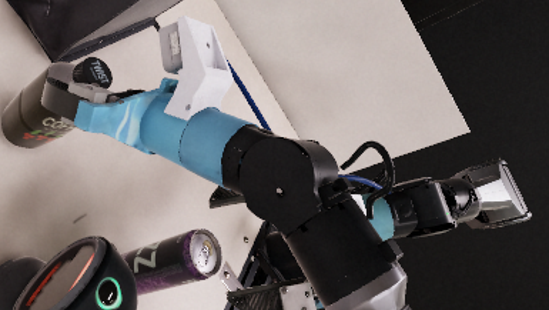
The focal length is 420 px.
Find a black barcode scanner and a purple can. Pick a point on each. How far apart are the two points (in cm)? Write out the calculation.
Black barcode scanner: pixel (86, 285), depth ≈ 36.4 cm
Purple can: pixel (144, 262), depth ≈ 50.4 cm
Offset across the image ≈ 4.0 cm
Depth offset = 50.4 - 36.4 = 14.0 cm
Straight-line distance = √(offset across the image² + depth offset²) = √(4.0² + 14.0²) = 14.6 cm
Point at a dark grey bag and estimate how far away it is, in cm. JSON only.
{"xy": [70, 13], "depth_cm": 59.3}
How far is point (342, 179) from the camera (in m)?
0.288
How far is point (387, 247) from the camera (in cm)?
26.3
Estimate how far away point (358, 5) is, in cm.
100.4
